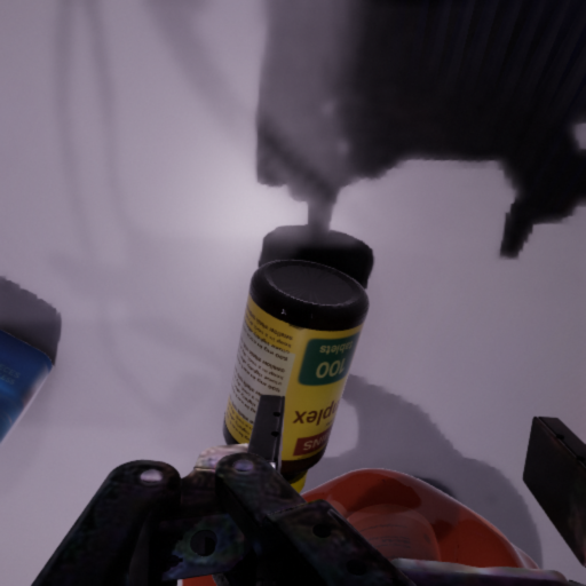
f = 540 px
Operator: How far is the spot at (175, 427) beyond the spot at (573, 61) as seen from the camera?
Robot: 8.5 cm
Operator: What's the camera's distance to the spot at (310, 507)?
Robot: 9.3 cm
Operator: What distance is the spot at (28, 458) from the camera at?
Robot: 30.1 cm
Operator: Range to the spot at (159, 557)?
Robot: 10.5 cm
